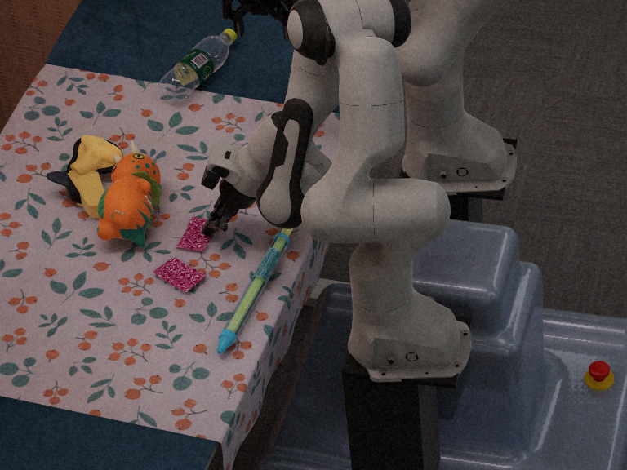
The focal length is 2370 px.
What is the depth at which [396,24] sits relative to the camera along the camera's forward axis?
4066 millimetres

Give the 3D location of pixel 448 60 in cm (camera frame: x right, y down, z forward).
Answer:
(24.9, -32.1, 435.3)

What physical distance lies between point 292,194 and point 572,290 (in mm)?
1353

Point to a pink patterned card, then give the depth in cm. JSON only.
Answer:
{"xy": [193, 231], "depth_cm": 457.4}

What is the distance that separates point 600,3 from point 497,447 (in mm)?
1916

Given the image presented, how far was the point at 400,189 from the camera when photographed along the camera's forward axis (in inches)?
159.13

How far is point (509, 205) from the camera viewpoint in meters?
5.66

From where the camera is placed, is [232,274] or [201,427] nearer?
[201,427]

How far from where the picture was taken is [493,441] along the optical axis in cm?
461.5

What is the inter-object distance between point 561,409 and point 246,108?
0.88 metres

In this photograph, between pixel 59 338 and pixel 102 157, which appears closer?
pixel 59 338

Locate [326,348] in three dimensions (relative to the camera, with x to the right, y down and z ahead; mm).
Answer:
(26, 235, 4891)

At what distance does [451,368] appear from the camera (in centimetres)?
424.8

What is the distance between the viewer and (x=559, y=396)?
474.4 centimetres

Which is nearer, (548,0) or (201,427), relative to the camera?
(201,427)

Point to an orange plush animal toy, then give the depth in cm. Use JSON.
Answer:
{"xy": [118, 205], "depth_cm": 450.5}

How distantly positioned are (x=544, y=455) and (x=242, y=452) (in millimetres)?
802

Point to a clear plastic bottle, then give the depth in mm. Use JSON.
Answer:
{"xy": [206, 64], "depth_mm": 4869}

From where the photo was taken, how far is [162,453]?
4.17m

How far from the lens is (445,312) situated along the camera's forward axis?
4.26m
